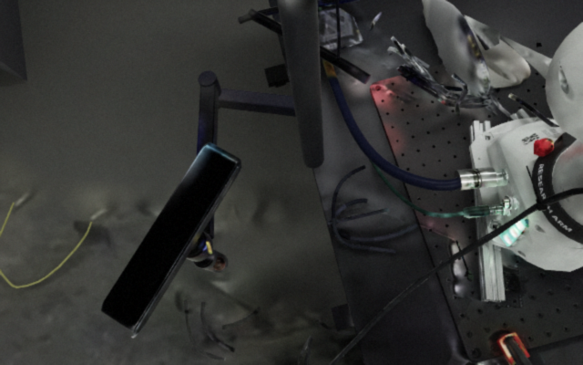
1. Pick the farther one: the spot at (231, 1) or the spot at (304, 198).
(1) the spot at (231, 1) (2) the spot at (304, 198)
(1) the spot at (231, 1)
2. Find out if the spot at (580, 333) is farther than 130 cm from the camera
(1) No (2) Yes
(1) No
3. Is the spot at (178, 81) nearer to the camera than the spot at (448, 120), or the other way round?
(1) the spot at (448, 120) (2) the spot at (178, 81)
(1) the spot at (448, 120)
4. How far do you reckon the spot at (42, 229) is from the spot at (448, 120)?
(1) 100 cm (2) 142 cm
(2) 142 cm
